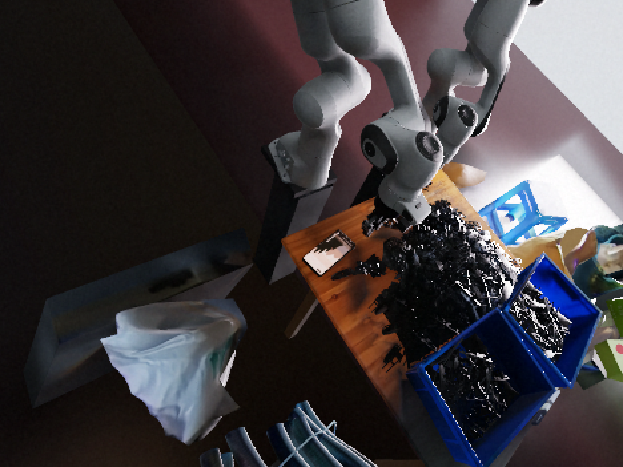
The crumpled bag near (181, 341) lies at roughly 1.04 meters from the camera.
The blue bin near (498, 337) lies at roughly 1.03 meters from the camera.
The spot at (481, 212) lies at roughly 2.34 meters from the camera.
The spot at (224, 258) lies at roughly 1.31 meters from the camera.
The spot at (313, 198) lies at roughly 1.26 meters from the camera.
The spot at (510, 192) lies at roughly 2.09 meters from the camera.
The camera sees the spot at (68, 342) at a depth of 1.12 meters.
